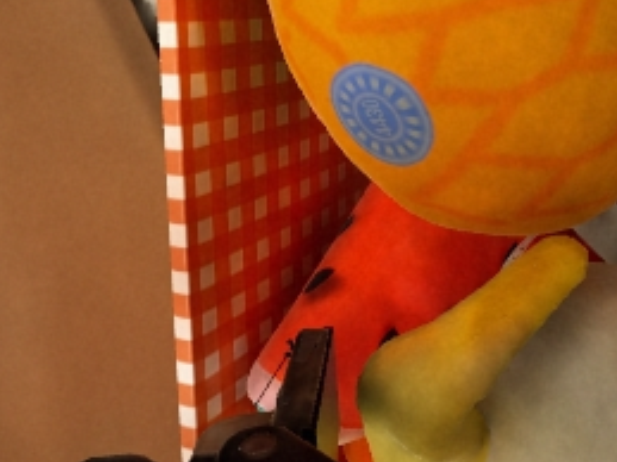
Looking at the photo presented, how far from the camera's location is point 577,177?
0.134 metres

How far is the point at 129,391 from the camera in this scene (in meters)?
0.264

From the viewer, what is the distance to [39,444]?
0.256 meters

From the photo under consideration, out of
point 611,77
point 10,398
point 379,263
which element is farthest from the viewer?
point 10,398

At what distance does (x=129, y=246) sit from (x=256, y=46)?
4.08 inches

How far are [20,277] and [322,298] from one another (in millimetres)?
110

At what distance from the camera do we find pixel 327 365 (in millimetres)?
141

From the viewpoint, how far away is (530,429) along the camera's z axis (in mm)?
144

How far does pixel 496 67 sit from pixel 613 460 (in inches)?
2.91

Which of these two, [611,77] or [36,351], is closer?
[611,77]

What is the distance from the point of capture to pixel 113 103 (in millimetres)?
262

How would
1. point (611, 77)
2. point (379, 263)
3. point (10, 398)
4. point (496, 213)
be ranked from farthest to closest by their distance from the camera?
point (10, 398) → point (379, 263) → point (496, 213) → point (611, 77)

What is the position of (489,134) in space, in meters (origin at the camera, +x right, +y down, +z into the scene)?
(0.029, -0.016, 0.127)

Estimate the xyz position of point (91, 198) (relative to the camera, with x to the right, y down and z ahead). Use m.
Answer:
(-0.068, -0.011, 0.260)

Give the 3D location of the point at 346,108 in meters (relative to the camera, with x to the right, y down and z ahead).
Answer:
(0.007, -0.022, 0.139)

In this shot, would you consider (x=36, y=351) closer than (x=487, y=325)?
No

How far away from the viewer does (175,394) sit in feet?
0.881

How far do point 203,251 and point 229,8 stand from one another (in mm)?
53

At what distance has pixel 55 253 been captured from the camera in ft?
0.843

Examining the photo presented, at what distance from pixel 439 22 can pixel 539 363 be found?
0.212 ft

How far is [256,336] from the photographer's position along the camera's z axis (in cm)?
20.1

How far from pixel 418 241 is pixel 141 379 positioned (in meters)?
0.117

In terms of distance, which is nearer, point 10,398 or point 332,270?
point 332,270
